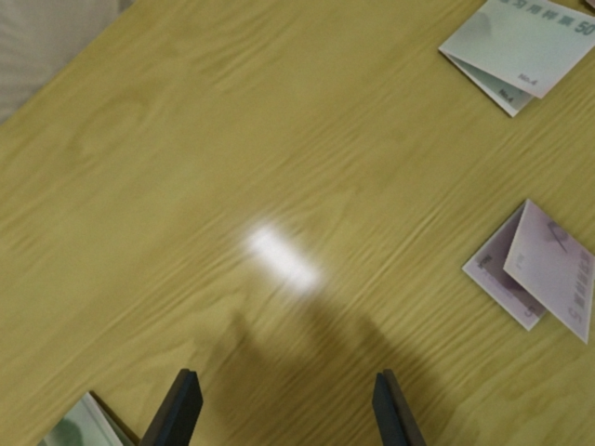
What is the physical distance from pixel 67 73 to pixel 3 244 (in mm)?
136

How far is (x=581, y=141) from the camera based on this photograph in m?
0.159

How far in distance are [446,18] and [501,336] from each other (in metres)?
0.229

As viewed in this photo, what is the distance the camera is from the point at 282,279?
15.9cm

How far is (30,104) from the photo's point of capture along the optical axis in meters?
0.173

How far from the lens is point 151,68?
0.172m

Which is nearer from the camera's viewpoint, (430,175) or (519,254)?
(519,254)

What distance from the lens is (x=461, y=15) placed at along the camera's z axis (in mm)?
167

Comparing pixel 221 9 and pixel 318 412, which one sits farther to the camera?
pixel 221 9

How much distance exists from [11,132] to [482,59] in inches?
13.56

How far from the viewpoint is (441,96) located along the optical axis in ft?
0.538

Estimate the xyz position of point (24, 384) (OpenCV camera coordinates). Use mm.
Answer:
(-191, 113, 160)

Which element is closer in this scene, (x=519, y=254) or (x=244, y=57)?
(x=519, y=254)

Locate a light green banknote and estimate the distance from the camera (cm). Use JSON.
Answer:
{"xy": [491, 49], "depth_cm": 15.5}

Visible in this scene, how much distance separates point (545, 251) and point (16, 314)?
35.8cm

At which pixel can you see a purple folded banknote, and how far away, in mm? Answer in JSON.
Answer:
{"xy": [529, 276], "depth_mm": 129}

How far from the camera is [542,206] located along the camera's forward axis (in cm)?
15.7

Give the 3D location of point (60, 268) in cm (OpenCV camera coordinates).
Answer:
(-17.1, 3.3, 16.4)

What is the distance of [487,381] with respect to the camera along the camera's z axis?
15.0 centimetres
